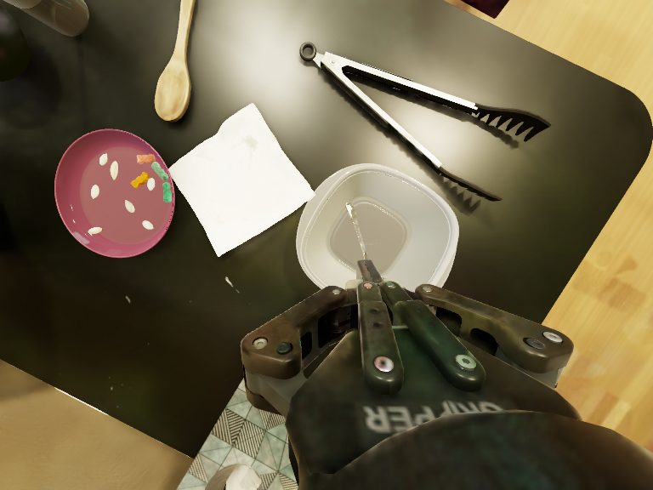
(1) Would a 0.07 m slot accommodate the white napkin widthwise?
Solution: Nope.
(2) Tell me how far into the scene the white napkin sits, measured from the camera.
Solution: Its depth is about 0.339 m.
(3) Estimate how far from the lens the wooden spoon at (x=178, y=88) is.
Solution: It's about 0.326 m away.
